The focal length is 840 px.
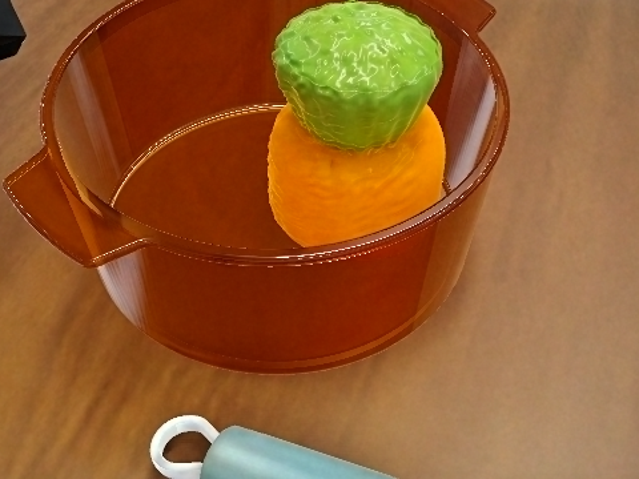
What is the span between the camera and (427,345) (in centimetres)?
16.4

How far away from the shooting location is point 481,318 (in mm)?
168

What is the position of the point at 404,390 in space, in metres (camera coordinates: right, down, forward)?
(0.016, 0.028, 0.157)

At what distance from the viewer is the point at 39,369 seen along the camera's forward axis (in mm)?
160

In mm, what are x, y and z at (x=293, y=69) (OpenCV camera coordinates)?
(-5, -30, 148)

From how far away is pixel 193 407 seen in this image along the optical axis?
0.507ft

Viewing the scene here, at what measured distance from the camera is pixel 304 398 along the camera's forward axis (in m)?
0.156

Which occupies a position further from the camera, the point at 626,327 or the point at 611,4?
the point at 611,4

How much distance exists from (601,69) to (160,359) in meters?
0.140

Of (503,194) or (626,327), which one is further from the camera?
(503,194)

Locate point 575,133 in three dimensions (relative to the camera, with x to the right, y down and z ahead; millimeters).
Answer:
(63, -26, 206)

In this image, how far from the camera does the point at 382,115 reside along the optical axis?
5.79 inches

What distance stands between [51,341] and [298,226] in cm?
5.3

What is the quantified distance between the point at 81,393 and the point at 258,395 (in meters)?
0.033

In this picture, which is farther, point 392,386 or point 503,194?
point 503,194

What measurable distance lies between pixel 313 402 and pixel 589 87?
0.118 m

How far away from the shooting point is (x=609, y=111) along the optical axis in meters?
0.212

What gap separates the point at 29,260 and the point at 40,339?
22 millimetres

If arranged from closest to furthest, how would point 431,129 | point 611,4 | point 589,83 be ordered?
point 431,129, point 589,83, point 611,4

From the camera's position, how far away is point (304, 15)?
0.520 ft

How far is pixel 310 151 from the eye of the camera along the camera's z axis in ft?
0.528

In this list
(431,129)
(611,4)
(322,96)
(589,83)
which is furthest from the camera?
(611,4)

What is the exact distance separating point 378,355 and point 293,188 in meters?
0.036
